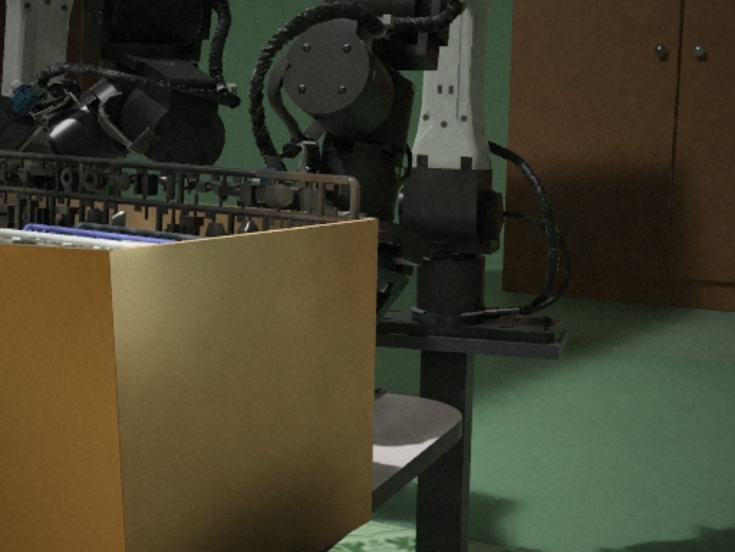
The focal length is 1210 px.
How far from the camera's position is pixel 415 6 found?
0.81 metres

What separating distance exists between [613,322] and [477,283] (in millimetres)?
1607

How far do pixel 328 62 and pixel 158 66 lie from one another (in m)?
0.17

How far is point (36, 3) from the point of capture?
109.1cm

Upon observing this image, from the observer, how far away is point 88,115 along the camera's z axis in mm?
896

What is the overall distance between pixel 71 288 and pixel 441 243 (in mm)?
643

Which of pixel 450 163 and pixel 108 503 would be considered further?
pixel 450 163

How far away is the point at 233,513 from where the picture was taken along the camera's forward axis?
21.06 inches

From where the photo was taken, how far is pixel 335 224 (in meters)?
0.59

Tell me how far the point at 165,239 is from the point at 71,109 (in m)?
0.27

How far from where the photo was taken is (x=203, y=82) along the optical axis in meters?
0.85

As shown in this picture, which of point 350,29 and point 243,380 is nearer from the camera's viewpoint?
point 243,380

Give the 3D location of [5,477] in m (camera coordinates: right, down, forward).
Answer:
(-0.150, 0.084, 0.504)

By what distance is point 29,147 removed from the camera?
0.85 m

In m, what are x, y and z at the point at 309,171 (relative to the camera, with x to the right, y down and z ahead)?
(-0.039, -0.070, 0.817)

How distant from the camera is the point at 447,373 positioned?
109.9 cm

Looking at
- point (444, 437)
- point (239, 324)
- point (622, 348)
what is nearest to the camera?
point (239, 324)
